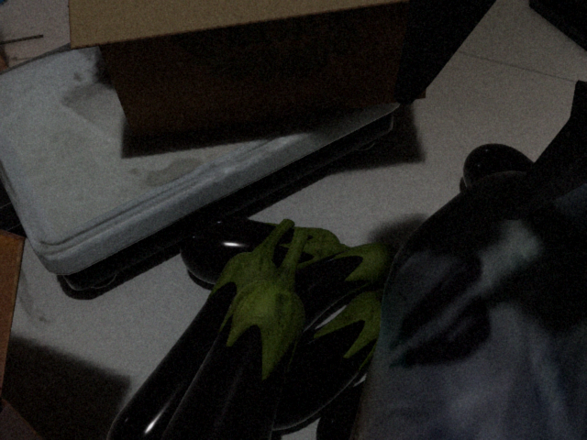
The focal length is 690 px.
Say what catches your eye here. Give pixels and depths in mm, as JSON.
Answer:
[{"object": "eggplant", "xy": [262, 332], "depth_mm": 484}]

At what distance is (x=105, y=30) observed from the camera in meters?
0.506

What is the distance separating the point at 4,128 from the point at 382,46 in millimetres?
395

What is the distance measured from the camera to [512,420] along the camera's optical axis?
38.3cm

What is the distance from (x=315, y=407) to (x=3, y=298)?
27.0 centimetres

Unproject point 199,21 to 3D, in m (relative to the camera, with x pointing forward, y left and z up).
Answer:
(0.504, 0.069, 0.146)

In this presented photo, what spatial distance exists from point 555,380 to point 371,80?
36.1cm

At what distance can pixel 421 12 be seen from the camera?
32.4 cm

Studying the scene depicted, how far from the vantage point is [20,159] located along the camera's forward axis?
678 millimetres

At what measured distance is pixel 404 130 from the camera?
0.780 m

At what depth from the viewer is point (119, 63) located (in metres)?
0.609

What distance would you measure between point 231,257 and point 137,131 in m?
0.162

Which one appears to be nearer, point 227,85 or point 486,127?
point 227,85

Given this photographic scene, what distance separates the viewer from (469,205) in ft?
1.408

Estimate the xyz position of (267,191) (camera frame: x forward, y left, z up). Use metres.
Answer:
(0.699, 0.027, 0.029)

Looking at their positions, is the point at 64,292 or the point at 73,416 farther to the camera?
the point at 64,292

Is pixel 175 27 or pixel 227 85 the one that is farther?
pixel 227 85

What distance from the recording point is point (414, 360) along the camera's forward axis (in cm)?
41.8
